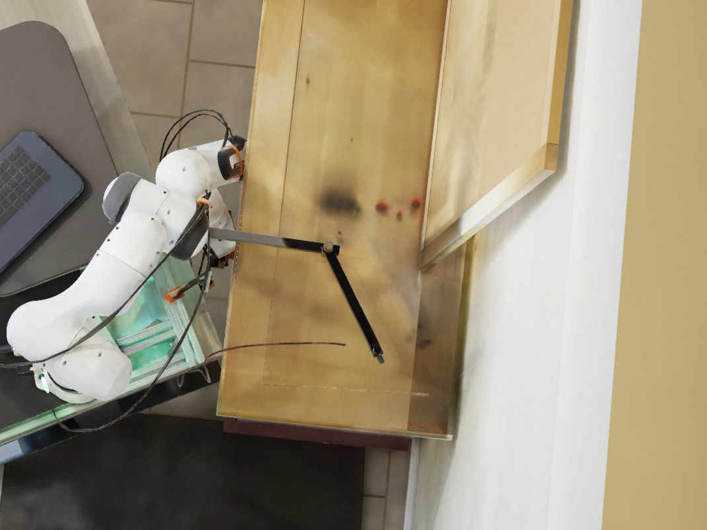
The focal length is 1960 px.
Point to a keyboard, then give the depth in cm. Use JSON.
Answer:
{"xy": [6, 219], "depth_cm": 391.6}

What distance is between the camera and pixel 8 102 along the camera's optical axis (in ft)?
13.052

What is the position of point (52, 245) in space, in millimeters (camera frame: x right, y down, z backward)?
(-608, -39, -3941)

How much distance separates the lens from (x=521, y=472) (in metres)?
3.123

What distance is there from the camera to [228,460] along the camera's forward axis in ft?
15.779

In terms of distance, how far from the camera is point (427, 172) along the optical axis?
4.093 metres

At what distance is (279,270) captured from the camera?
4.039m

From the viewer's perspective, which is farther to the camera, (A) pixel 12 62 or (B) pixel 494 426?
(A) pixel 12 62

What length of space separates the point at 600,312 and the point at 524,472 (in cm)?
56.6

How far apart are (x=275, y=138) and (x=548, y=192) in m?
1.050

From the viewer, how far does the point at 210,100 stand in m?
4.950

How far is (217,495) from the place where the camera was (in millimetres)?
4795

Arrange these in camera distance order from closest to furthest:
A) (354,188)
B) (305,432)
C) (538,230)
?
(538,230) < (354,188) < (305,432)

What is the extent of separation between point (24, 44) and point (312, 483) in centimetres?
140.4

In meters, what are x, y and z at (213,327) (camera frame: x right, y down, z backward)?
(-0.295, 0.132, -4.133)

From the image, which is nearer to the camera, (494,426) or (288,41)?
(494,426)

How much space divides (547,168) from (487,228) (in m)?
0.904

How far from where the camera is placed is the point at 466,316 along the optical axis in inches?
161.41
